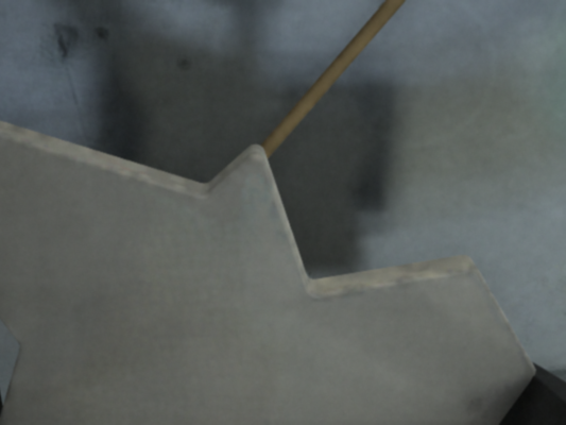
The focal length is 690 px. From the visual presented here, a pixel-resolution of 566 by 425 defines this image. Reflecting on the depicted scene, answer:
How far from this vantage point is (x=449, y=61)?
15.8cm

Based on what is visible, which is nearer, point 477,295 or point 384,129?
point 477,295

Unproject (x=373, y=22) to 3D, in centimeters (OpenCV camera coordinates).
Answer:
(2.0, -4.2, 15.2)

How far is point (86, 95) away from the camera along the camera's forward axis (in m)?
0.156

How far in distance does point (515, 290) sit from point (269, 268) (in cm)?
10.8

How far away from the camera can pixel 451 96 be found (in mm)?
161

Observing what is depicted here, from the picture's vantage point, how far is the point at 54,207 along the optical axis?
0.284 feet

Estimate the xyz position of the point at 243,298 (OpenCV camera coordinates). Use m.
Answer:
(-0.005, 0.012, 0.093)

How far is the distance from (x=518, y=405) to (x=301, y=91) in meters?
0.083

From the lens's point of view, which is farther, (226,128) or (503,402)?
(226,128)

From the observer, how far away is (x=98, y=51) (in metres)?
0.153

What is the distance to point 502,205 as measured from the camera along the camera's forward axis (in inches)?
6.71

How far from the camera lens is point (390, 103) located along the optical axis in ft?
0.526

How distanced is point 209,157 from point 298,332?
7.6 cm

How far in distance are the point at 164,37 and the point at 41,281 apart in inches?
3.09

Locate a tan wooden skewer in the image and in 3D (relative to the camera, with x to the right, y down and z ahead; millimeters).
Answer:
(304,105), at (5, -24, 157)

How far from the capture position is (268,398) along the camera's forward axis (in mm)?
101
